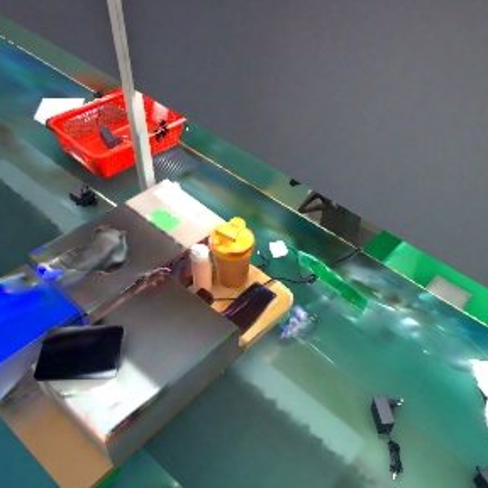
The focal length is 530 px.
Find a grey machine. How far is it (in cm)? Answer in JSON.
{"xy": [127, 407], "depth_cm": 90.1}
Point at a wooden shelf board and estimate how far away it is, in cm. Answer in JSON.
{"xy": [73, 463], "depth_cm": 92.6}
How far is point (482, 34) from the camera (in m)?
0.599
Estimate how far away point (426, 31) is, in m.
0.640
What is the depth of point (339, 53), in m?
0.738
